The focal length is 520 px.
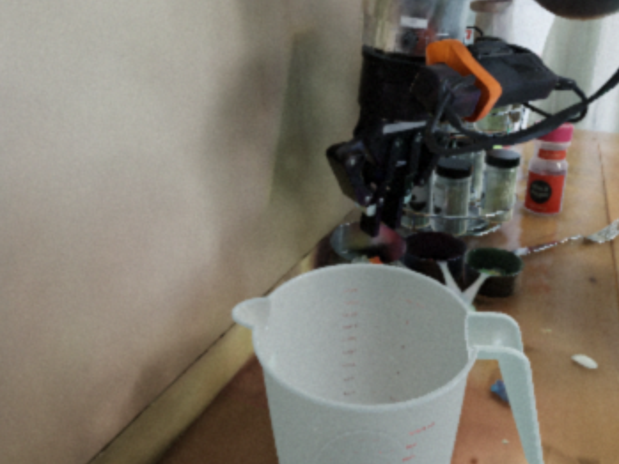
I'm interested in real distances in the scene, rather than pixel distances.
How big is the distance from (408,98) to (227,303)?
8.59 inches

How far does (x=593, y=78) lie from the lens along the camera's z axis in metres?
1.394

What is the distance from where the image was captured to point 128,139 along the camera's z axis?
317 millimetres

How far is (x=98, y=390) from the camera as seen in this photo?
0.326 m

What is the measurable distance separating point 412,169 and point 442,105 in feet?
0.497

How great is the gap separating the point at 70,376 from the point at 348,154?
0.243m

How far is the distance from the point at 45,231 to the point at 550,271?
50.6cm

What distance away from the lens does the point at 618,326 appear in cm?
47.8

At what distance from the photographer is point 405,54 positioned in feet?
1.222

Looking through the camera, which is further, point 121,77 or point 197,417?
point 197,417

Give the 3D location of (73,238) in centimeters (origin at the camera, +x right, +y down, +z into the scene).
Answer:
(-12.4, 0.1, 29.5)

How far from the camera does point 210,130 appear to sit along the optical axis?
381mm

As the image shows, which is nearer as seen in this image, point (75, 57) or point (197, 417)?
point (75, 57)

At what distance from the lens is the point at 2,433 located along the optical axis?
278 millimetres

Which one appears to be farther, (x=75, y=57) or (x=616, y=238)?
(x=616, y=238)

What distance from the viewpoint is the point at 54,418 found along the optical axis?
30.3cm

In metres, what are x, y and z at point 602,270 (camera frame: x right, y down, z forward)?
(0.340, 0.042, 0.570)
